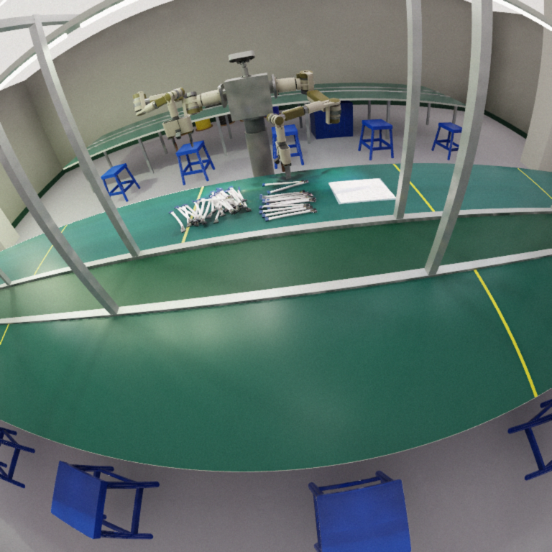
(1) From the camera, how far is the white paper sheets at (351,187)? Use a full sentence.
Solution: The distance between the lens and the white paper sheets at (351,187) is 1.338 metres.
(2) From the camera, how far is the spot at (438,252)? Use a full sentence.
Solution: The distance between the lens and the spot at (438,252) is 0.801 metres.
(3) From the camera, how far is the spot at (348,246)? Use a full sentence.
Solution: The distance between the lens and the spot at (348,246) is 1.064 metres.
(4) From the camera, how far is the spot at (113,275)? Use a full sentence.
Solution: The distance between the lens and the spot at (113,275) is 1.153 metres.
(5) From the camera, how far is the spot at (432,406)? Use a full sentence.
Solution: The distance between the lens and the spot at (432,406) is 0.600 metres.
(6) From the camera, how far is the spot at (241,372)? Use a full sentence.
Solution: The distance between the lens and the spot at (241,372) is 0.762 metres.
